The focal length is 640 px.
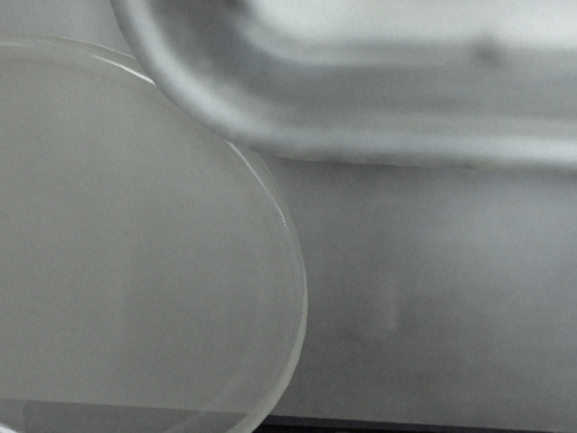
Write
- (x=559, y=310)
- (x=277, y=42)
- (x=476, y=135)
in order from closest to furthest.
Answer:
(x=476, y=135) < (x=277, y=42) < (x=559, y=310)

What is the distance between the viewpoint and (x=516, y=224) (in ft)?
0.461

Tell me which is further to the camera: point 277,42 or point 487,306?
point 487,306

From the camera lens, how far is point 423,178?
0.451 feet

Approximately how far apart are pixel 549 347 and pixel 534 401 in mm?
16

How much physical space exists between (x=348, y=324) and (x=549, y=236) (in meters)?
0.050

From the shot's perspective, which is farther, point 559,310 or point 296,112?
point 559,310

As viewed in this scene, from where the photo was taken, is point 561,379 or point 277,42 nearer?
point 277,42

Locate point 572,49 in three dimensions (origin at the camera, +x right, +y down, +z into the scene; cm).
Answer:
(5.4, -3.2, 12.2)

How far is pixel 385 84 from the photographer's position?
0.376ft

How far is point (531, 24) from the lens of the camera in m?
0.122

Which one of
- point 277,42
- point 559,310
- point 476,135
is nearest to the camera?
point 476,135

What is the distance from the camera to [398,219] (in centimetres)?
14.2

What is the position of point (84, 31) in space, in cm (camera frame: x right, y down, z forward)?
(-4.1, -3.7, 12.9)

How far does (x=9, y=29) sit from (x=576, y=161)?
0.362ft

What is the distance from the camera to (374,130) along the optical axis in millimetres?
104

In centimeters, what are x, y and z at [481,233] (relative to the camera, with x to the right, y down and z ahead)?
(4.3, 0.4, 14.2)

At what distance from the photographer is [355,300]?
150mm

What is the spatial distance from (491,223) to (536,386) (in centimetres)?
4.6

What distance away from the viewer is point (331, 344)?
156mm

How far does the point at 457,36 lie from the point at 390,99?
25 mm

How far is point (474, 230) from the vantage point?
0.464ft
